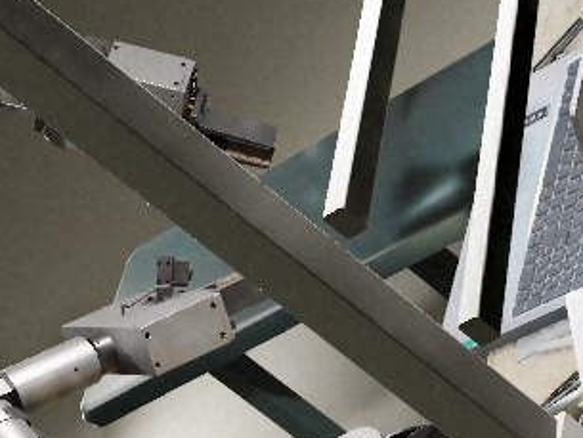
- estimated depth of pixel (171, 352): 2.21 metres
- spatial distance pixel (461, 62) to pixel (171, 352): 1.20 metres
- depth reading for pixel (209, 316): 2.23 metres
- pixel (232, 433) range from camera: 3.91 metres
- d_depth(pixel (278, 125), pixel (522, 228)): 1.94 metres
